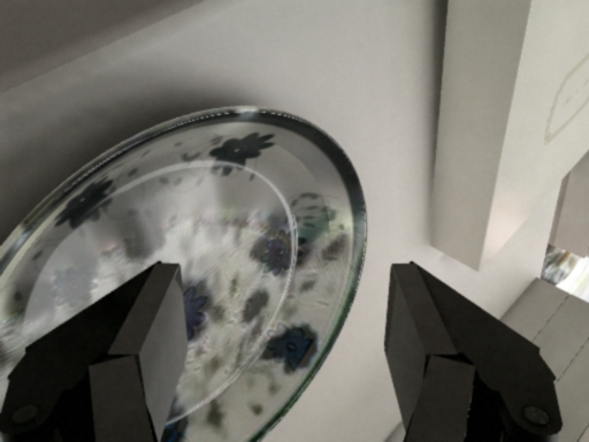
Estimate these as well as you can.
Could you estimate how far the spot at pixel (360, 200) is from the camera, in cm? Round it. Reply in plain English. That's 23 centimeters.
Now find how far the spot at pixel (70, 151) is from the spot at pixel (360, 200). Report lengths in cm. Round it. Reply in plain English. 13 centimeters
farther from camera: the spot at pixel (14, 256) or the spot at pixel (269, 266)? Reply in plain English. I'd go with the spot at pixel (269, 266).
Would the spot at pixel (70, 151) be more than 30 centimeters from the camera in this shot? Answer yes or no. no
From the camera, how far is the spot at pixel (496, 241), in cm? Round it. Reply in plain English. I'd estimate 35 centimeters.
